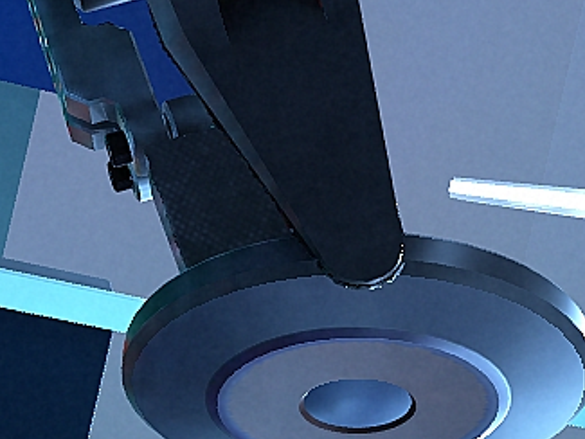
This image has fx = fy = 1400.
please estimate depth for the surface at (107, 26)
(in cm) 21.5
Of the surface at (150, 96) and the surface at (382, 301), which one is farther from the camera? surface at (150, 96)
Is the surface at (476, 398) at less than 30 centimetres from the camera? Yes
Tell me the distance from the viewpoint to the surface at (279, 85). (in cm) 13.6
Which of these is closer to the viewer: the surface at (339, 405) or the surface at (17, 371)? surface at (339, 405)
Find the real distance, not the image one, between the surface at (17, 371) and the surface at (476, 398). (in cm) 178.9
